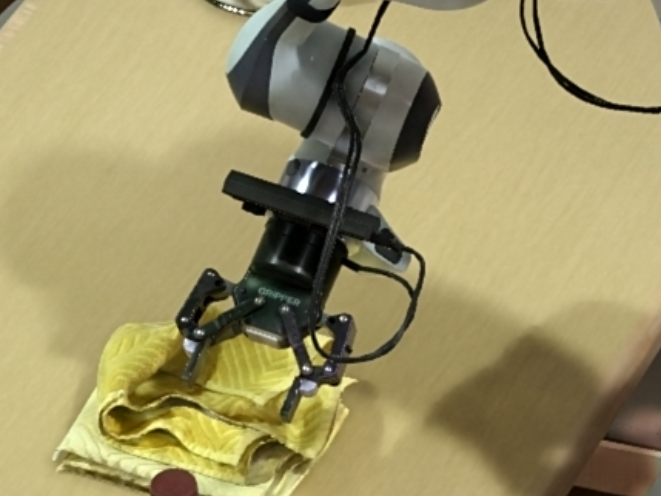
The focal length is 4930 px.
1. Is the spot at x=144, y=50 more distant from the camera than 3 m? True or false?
true
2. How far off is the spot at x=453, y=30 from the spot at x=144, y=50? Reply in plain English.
The distance is about 0.30 m.
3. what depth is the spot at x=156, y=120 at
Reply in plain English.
Close to 4.72 m.
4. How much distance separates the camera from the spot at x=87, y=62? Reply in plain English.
That's 4.79 m.
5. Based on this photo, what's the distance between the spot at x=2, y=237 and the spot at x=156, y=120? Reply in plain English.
It's about 0.22 m.
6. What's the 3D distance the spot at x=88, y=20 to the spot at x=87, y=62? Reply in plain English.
Roughly 0.06 m in a straight line.
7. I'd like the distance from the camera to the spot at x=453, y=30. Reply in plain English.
I'd say 4.81 m.
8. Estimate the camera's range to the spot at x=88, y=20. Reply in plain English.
It's about 4.83 m away.
